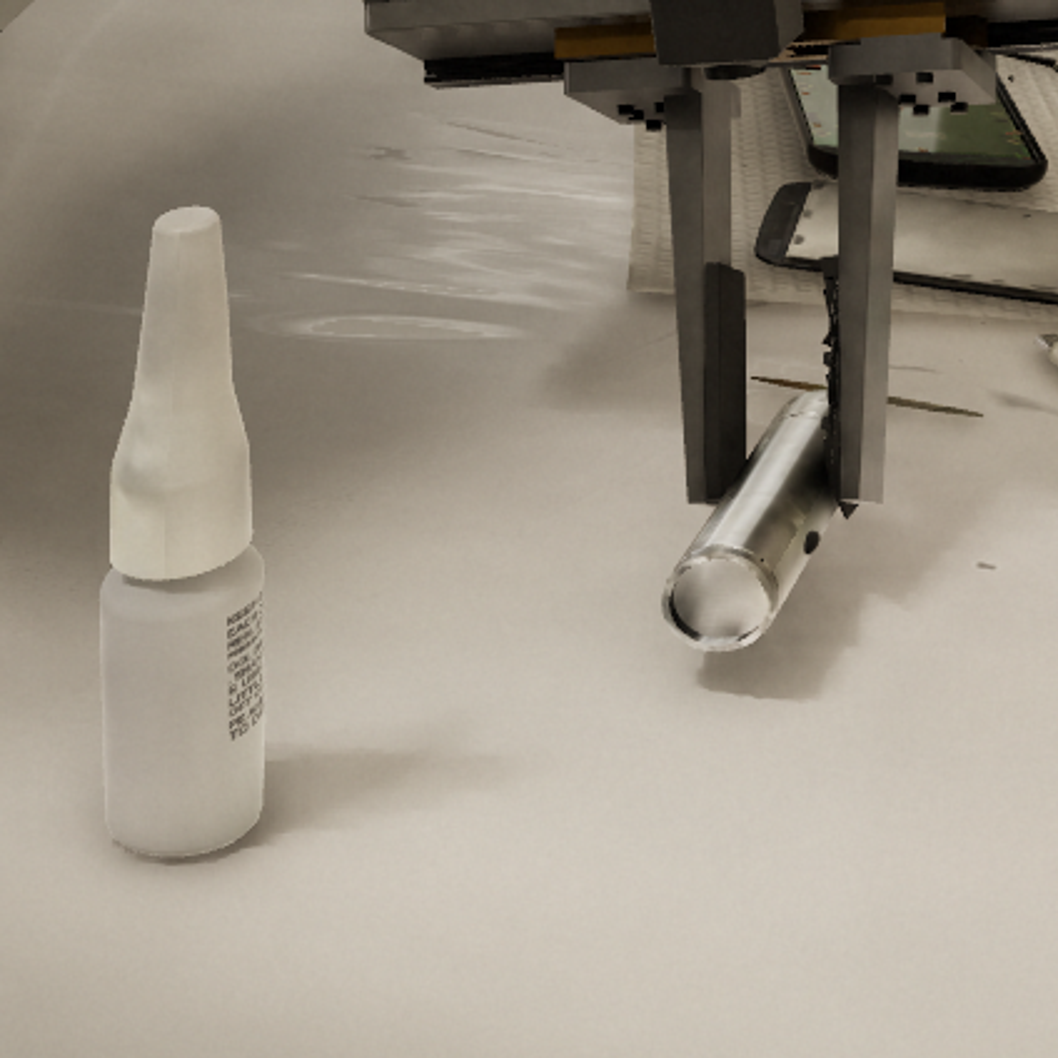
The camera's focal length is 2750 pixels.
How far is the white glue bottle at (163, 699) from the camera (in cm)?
44.4
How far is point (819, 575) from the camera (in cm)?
57.1
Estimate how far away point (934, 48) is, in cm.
52.8
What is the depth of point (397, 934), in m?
0.442
